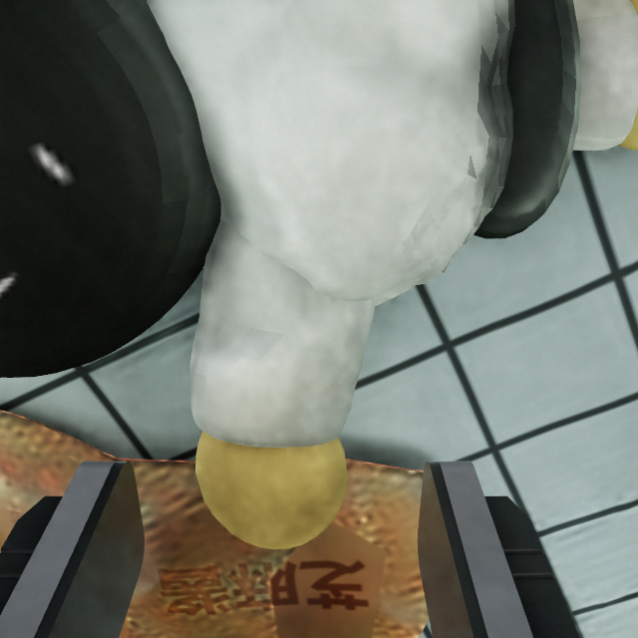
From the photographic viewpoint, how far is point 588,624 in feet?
0.708

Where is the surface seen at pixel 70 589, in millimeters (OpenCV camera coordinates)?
(-30, 33, 78)

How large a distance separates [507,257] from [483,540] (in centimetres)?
9.2

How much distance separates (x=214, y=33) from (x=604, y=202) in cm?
11.0

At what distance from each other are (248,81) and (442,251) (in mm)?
40

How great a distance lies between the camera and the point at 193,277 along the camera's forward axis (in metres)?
0.109

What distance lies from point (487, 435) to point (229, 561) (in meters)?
0.082

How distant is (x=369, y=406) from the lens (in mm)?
180

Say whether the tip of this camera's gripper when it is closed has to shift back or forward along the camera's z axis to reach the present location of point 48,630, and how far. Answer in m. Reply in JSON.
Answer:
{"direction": "back", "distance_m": 0.029}

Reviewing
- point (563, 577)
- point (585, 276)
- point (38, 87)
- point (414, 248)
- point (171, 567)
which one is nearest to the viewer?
point (38, 87)

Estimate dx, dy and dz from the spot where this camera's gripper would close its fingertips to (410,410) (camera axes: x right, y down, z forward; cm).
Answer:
(3.2, -0.7, 7.8)

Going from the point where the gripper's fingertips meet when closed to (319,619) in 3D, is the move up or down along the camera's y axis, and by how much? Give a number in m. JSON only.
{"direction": "down", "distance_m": 0.061}

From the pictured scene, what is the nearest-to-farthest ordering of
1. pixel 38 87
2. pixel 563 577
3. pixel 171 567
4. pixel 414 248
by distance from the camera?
pixel 38 87, pixel 414 248, pixel 171 567, pixel 563 577

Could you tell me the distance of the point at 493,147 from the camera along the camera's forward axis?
9.5 centimetres

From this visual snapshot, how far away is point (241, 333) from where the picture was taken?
106mm

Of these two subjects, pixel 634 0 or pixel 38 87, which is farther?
pixel 634 0

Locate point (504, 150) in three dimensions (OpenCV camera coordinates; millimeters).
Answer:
(28, -26, 99)

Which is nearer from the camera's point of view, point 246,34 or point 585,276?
point 246,34

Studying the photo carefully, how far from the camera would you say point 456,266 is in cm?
16.3

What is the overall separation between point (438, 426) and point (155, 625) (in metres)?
0.107

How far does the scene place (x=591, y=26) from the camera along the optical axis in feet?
0.367

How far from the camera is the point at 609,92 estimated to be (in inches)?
4.46

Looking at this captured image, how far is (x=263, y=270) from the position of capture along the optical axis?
0.100 metres

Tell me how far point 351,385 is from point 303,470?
1.7 cm

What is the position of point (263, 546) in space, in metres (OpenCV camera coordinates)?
(-0.010, 0.041, 0.118)

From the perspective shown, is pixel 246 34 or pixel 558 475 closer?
pixel 246 34

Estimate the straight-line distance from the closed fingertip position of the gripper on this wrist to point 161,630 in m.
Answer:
0.125
